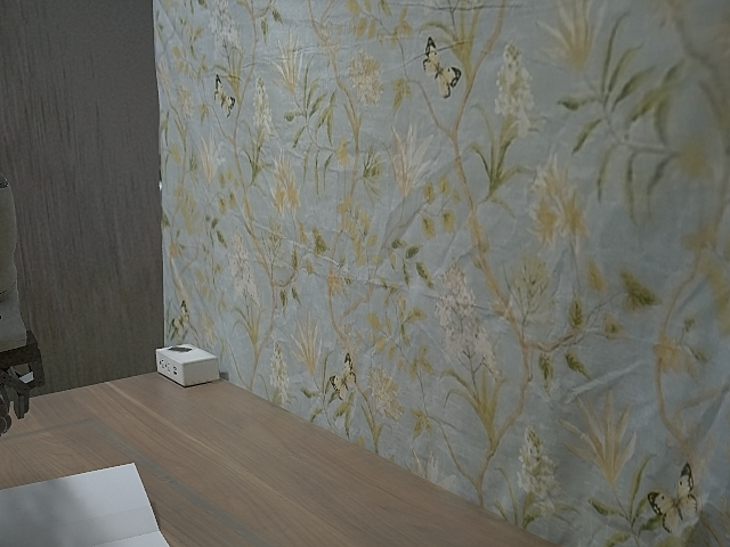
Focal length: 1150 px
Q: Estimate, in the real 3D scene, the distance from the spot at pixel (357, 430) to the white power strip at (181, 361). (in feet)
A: ~1.7 feet
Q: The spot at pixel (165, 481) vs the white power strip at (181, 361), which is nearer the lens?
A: the spot at pixel (165, 481)
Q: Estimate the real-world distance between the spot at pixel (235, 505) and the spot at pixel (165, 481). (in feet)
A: ~0.5 feet
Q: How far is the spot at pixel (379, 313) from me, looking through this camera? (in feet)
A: ~5.3 feet
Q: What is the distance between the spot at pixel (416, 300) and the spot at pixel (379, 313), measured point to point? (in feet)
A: ~0.4 feet
